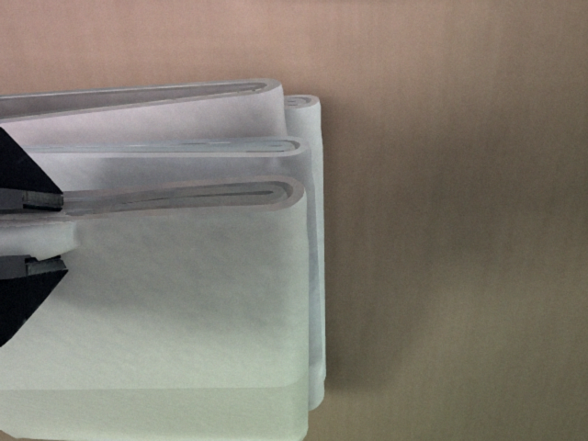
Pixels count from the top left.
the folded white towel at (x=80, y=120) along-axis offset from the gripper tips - 1.6 inches
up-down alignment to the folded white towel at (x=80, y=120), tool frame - up: 1.7 inches
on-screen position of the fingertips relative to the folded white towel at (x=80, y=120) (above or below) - below
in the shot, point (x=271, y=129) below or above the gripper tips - above
